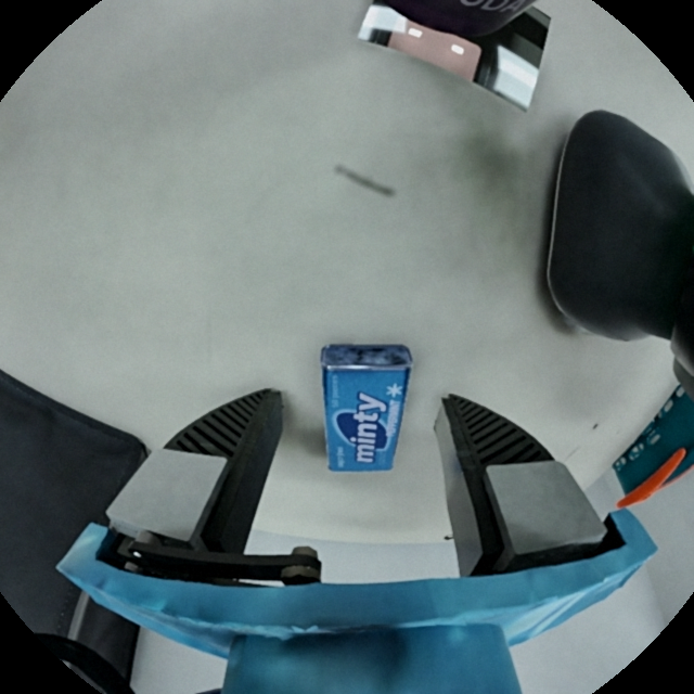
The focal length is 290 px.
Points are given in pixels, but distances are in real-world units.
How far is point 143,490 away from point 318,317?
0.312 feet

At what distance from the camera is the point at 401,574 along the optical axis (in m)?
0.250

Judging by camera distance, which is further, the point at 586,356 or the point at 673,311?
the point at 586,356

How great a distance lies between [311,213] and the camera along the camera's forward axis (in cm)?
10.1

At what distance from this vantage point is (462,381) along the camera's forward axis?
0.146 m

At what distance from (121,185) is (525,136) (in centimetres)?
17.0

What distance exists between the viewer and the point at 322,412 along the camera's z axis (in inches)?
6.19

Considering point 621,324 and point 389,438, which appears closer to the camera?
point 621,324

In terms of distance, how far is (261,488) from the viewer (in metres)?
0.099

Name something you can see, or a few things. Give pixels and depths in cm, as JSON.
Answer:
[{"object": "blue box", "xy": [378, 400], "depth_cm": 13.0}]

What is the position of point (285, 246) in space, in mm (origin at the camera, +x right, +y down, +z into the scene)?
(-24, -39, 108)

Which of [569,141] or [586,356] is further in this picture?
[586,356]

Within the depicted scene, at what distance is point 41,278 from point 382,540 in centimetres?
38.1

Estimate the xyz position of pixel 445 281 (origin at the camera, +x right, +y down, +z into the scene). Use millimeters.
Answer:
(41, -28, 116)

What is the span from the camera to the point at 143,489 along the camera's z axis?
6.6 centimetres

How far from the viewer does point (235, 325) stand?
0.127 metres

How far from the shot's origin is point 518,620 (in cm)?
3.2

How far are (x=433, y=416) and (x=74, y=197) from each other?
228 mm
